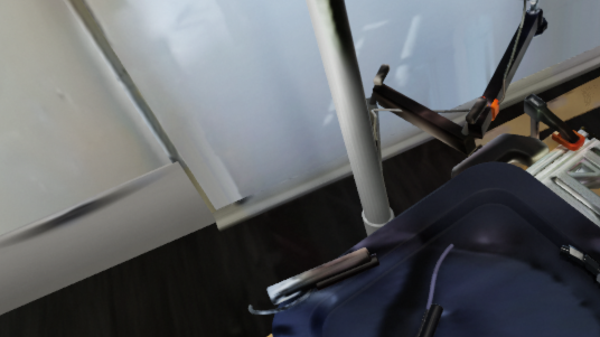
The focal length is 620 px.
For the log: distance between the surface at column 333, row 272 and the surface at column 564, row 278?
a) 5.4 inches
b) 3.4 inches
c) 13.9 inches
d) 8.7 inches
d
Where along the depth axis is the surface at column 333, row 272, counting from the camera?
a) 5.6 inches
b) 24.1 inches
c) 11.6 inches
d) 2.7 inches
b
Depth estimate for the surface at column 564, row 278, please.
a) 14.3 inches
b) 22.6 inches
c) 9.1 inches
b
